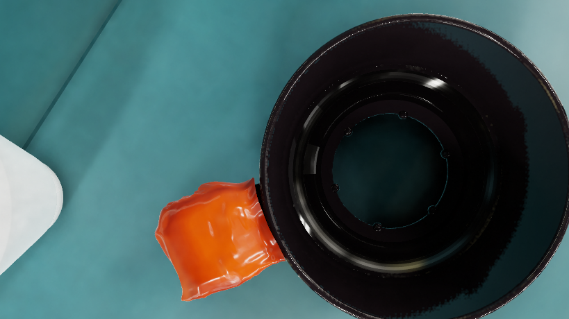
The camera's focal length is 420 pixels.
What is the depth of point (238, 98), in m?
0.163
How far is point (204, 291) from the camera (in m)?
0.094
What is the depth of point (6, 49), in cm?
16.5
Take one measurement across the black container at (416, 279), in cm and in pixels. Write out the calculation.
Actual size ≈ 7.1 cm
Opposite edges: (351, 316), (391, 16)
Apparent size = √((391 − 351)² + (316 − 16)²) = 303 px
